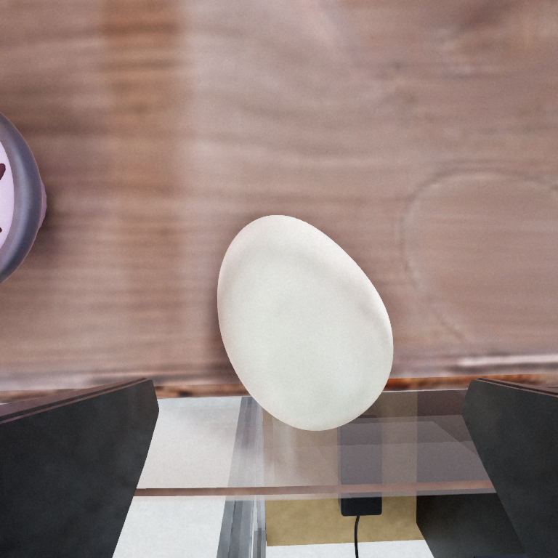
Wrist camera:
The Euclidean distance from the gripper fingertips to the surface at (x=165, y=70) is 9.7 cm.
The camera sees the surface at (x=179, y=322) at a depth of 13.0 cm.
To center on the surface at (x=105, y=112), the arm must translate left.
